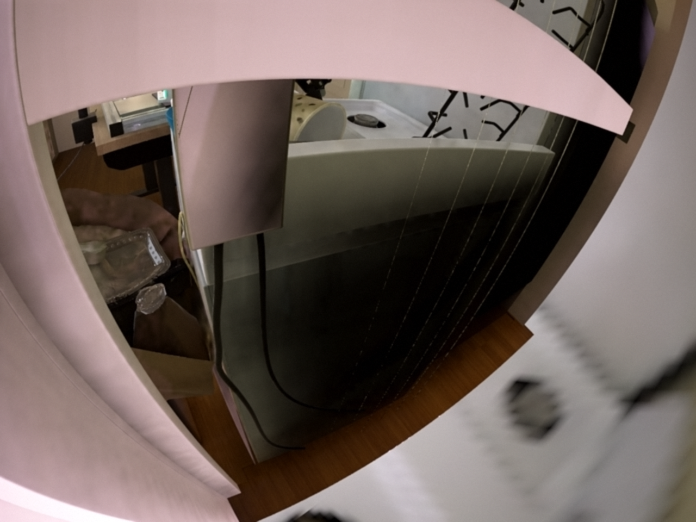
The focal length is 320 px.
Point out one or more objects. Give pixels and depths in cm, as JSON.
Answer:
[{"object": "clear plastic container", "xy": [154, 299], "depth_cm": 37.1}]

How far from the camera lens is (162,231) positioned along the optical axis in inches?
21.65

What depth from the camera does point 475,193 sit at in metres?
0.446

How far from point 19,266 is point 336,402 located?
0.774 m

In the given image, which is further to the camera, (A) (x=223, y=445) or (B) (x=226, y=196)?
(A) (x=223, y=445)

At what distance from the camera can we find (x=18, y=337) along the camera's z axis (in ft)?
0.409

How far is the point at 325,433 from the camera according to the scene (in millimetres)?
986

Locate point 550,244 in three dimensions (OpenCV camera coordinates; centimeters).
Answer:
(70.1, -5.6, 96.6)

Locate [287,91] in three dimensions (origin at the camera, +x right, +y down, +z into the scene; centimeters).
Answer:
(-4.0, -11.3, 19.1)

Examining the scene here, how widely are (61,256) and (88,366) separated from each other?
0.124 meters

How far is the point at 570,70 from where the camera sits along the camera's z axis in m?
0.326

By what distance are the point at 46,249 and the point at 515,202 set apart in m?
0.660

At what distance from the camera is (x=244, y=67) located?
154 mm

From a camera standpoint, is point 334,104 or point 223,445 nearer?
point 334,104

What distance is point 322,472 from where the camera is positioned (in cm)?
92.3

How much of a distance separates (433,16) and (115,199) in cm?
55.2

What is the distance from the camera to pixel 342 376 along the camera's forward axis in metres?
0.673

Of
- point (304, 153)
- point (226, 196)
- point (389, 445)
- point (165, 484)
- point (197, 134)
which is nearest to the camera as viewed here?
point (197, 134)
